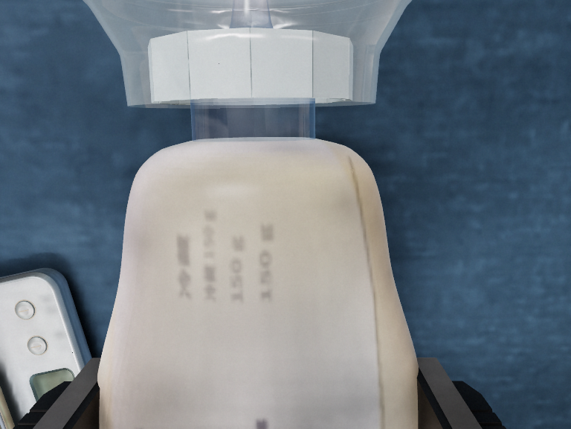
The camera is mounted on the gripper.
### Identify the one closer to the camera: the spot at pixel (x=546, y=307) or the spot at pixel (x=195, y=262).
the spot at pixel (x=195, y=262)

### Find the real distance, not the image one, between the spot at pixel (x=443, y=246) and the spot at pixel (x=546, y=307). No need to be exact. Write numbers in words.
four centimetres

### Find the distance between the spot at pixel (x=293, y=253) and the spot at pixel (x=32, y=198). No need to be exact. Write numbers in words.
eleven centimetres

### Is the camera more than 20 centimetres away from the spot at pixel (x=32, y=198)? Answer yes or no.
no

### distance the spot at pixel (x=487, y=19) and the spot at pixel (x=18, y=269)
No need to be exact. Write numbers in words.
seventeen centimetres

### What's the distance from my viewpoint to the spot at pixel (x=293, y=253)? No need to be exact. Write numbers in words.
eight centimetres

